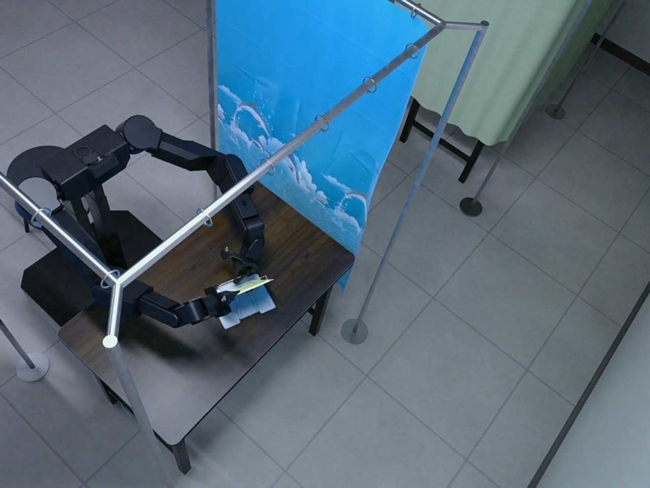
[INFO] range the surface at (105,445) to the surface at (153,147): 1.4 meters
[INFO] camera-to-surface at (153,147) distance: 2.1 meters
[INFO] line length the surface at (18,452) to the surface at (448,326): 2.1 meters
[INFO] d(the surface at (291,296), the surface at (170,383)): 0.5 meters
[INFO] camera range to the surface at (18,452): 2.5 meters
